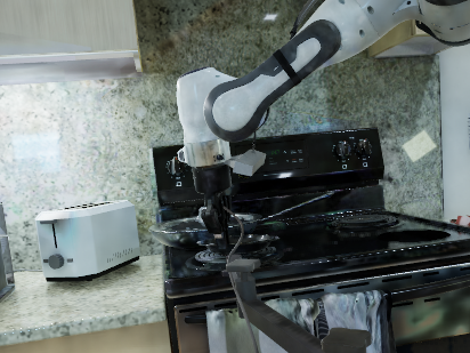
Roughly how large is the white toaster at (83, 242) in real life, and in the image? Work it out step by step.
Actual size ~ 27.9 cm
Endpoints: (40, 249), (137, 234)
Size in pixels = sqrt((137 - 40)**2 + (249 - 234)**2) = 98 px
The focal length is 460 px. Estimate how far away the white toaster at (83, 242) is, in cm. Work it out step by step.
Depth = focal length * actual size / size in pixels = 460 * 27.9 / 98 = 131.0 cm
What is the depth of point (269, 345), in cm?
86.7
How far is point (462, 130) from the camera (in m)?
1.713
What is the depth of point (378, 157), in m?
1.538
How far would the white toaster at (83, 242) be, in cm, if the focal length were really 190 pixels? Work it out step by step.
Depth = focal length * actual size / size in pixels = 190 * 27.9 / 98 = 54.1 cm
